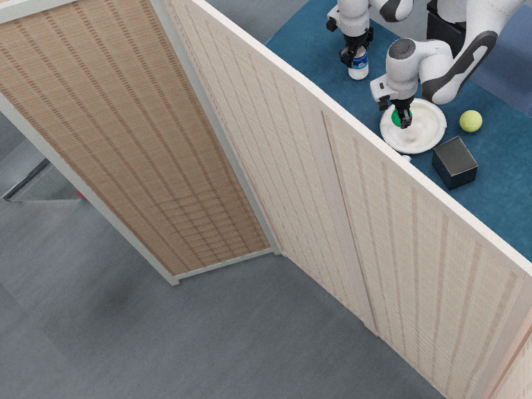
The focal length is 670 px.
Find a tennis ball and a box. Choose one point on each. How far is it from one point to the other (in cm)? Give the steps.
Tennis ball: at (470, 122), depth ≈ 203.0 cm
Box: at (451, 174), depth ≈ 192.5 cm
Difference in the image plane ≈ 18.3 cm
Depth difference = 203.0 - 192.5 = 10.5 cm
Straight-line distance = √(difference in the image plane² + depth difference²) = √(18.3² + 10.5²) = 21.1 cm
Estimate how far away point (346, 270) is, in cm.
207.7
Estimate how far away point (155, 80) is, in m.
1.627
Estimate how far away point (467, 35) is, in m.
1.650
